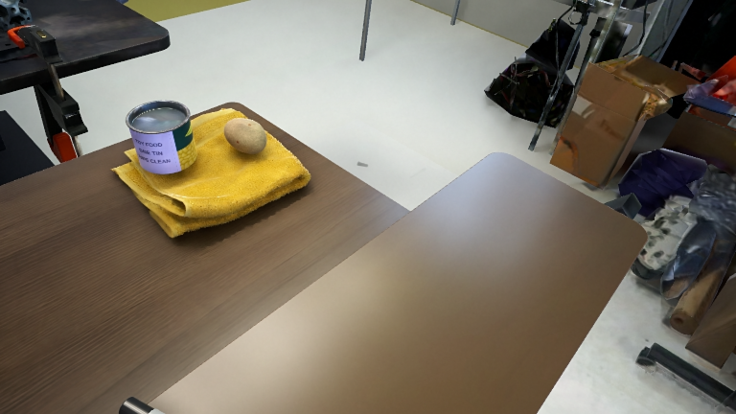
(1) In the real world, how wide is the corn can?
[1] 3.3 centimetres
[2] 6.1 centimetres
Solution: 2
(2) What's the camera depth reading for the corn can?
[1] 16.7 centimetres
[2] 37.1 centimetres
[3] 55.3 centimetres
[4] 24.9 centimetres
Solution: 3
